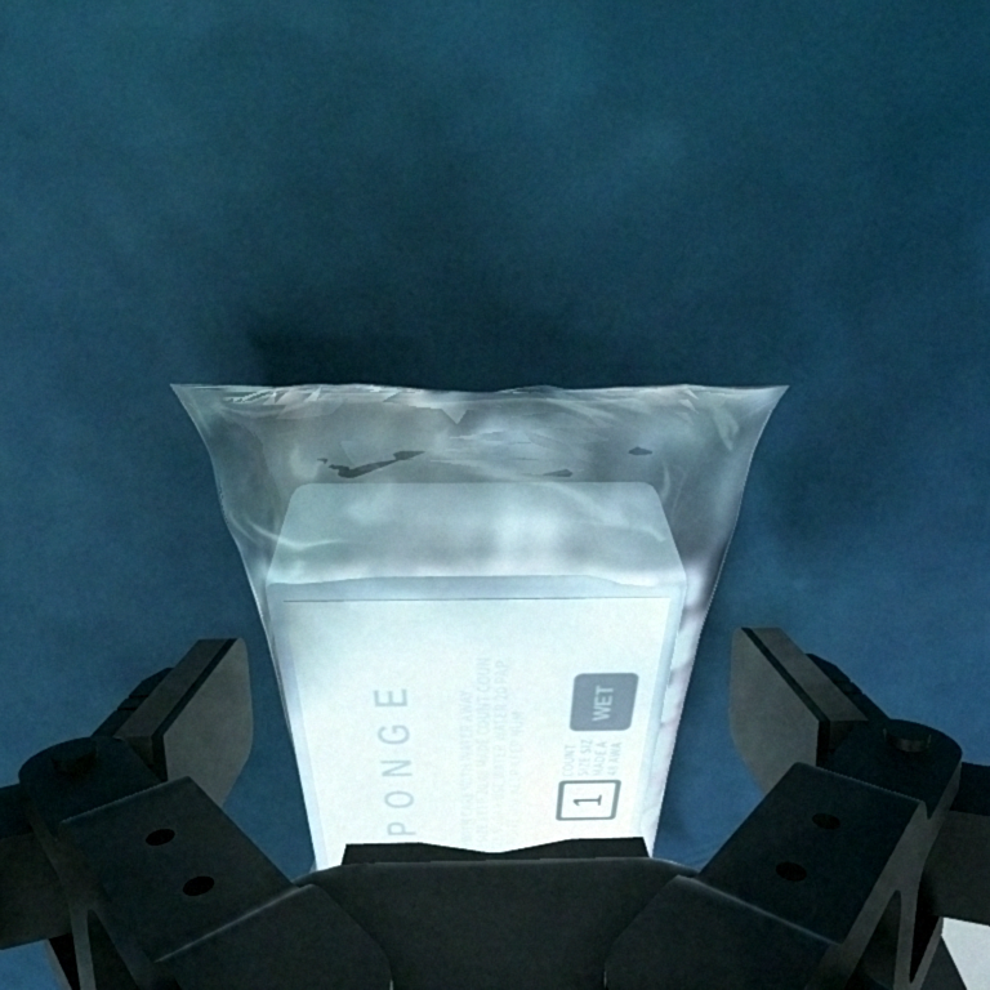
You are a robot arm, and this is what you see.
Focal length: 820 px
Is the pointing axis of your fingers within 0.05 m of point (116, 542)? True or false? False.
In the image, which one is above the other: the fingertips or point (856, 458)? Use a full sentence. Point (856, 458) appears above the fingertips in the image.
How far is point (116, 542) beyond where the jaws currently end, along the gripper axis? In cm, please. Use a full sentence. The approach depth from the fingertips to point (116, 542) is about 1.7 cm.
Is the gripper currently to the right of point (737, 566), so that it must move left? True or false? False.
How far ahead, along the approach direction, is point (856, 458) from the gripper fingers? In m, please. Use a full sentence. The approach-axis offset between the TCP and point (856, 458) is 0.013 m.
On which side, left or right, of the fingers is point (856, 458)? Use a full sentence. With respect to the fingers, point (856, 458) is located on the right.
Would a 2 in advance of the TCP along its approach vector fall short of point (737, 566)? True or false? False.
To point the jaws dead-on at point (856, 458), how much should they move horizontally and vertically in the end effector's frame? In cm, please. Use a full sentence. Move the gripper 7.0 cm to the right and 3.7 cm up.
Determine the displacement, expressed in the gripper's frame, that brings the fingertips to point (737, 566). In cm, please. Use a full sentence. The gripper should go 5.2 cm to the right, 1.3 cm up and 2.3 cm forward.
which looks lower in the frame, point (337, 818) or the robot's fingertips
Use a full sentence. Point (337, 818) is lower in the frame.
